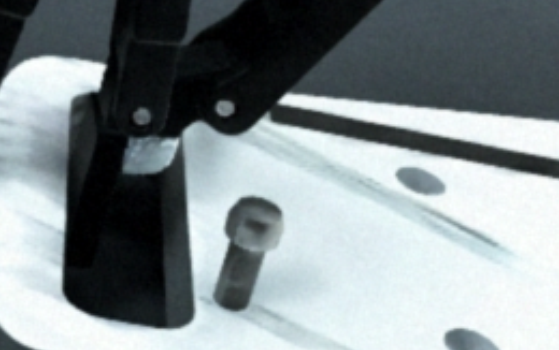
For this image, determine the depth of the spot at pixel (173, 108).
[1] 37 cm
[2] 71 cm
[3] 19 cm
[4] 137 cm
1

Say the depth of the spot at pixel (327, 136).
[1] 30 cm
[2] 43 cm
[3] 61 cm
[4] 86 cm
2

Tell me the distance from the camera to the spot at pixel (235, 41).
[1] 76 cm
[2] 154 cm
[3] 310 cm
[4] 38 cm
4

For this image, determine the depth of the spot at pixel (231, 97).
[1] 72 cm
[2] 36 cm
2

